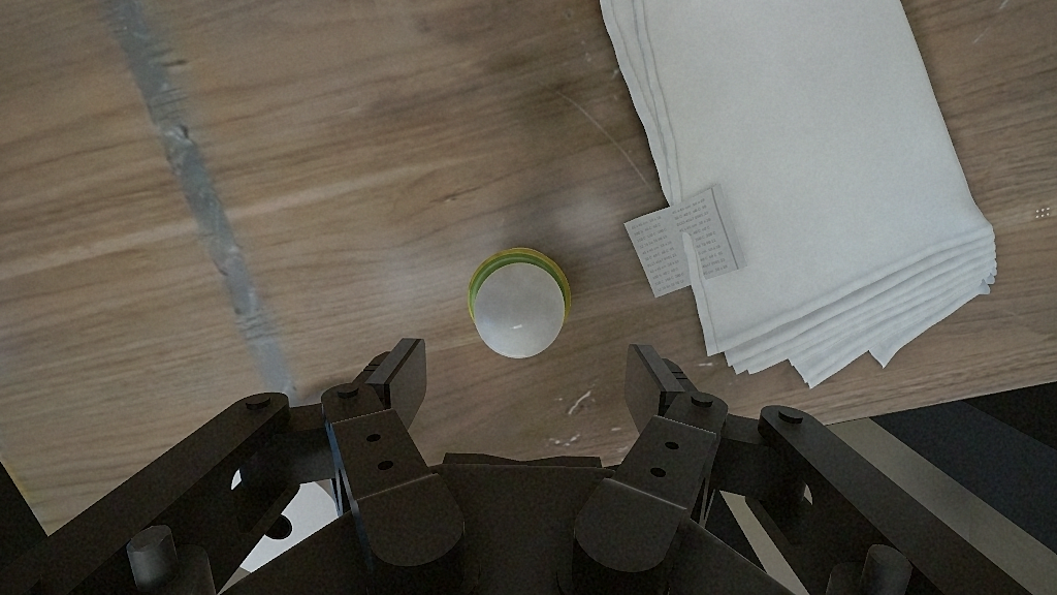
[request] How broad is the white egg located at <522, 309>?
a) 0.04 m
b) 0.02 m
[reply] a) 0.04 m
